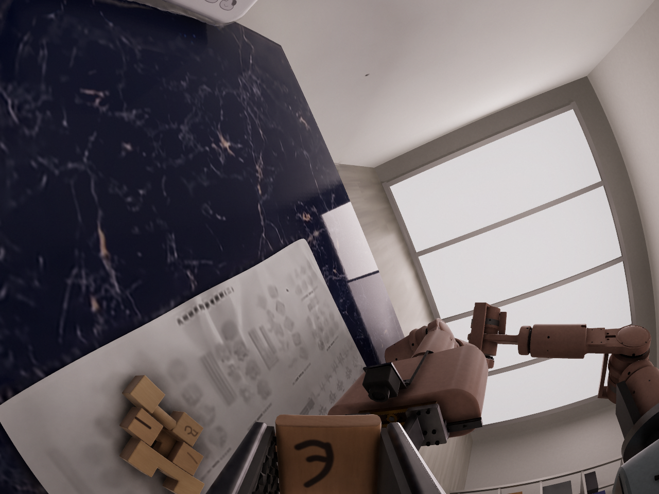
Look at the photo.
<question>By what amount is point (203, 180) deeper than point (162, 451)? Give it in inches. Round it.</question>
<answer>6 inches</answer>
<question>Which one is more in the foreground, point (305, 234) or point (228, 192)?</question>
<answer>Point (228, 192)</answer>
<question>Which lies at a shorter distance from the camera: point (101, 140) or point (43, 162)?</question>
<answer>Point (43, 162)</answer>
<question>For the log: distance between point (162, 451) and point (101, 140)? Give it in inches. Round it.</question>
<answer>11 inches</answer>
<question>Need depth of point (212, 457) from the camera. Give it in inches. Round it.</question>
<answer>9 inches</answer>
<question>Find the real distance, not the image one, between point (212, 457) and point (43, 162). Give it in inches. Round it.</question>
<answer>11 inches</answer>
